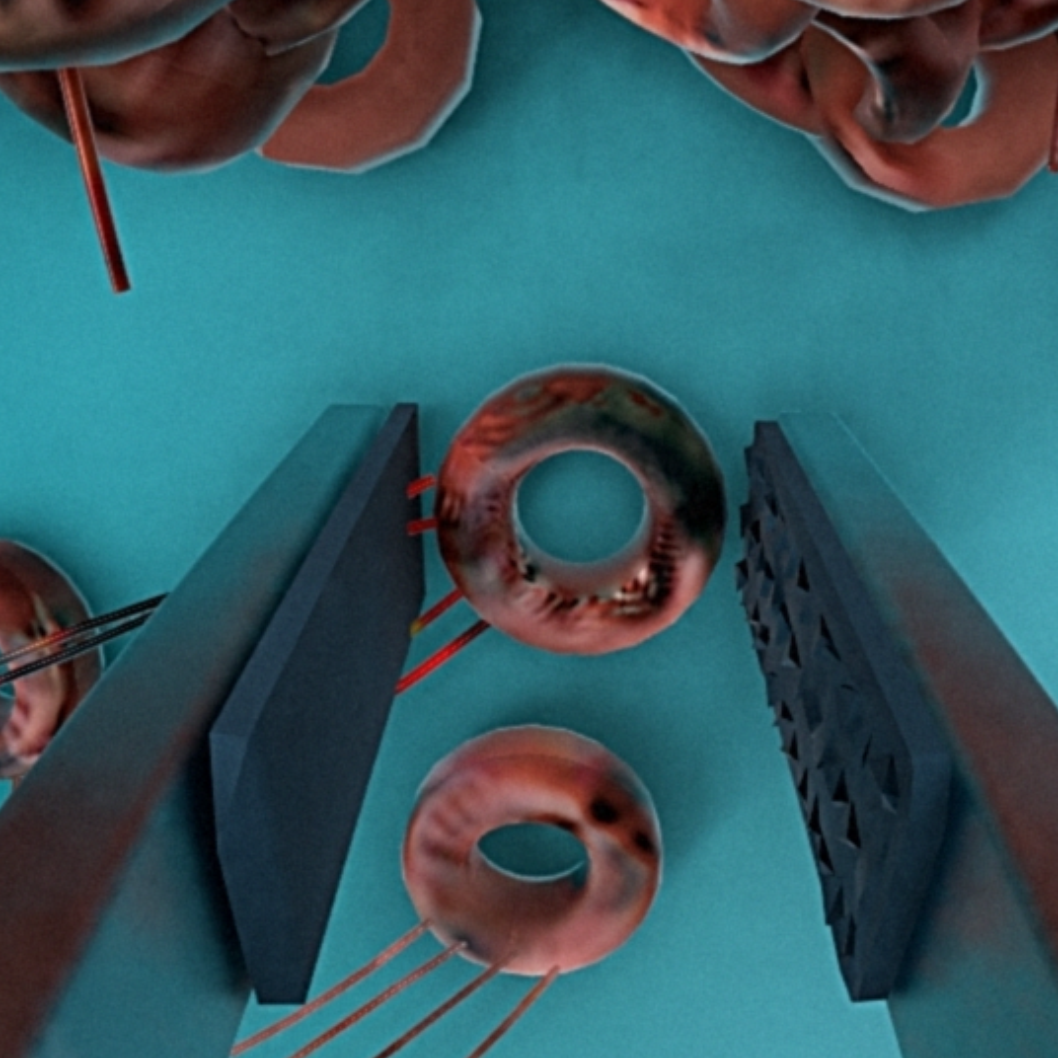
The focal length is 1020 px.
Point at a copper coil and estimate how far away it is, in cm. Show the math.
Pixel: (672, 541)
Edges: (436, 538), (723, 479)
Span in the image = sqrt((723 - 436)**2 + (538 - 479)**2) = 293 px
Physical span ~ 2.6 cm
Depth = focal length * physical span / span in the image = 1020 * 2.6 / 293 = 9.1 cm
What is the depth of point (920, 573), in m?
0.062
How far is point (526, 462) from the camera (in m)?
0.089
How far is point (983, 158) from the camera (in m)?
0.083
